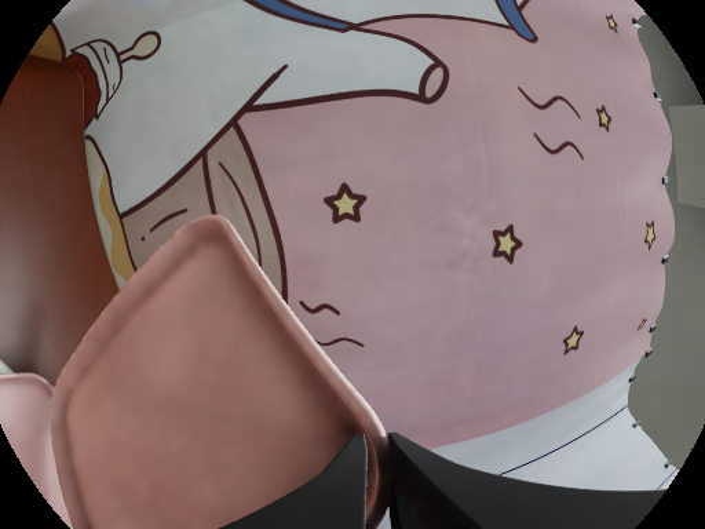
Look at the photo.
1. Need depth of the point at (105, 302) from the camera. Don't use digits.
Two hundred forty-nine millimetres
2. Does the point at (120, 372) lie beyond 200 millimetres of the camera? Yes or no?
No
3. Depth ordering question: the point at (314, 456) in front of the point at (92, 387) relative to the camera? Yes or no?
Yes
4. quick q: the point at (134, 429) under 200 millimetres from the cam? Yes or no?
Yes
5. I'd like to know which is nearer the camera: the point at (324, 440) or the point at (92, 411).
The point at (324, 440)
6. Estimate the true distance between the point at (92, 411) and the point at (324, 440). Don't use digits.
One hundred sixty-eight millimetres
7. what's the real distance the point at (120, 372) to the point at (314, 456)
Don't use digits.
One hundred thirty millimetres
